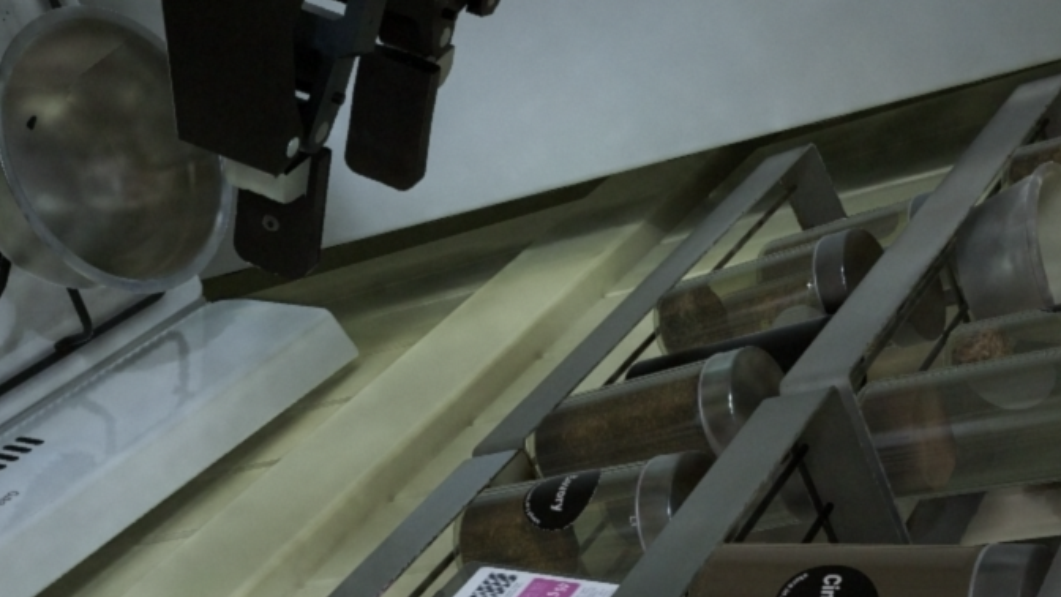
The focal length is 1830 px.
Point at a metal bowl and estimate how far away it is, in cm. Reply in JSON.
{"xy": [86, 231], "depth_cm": 115.6}
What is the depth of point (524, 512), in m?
0.633
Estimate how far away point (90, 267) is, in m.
1.041
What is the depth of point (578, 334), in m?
1.082
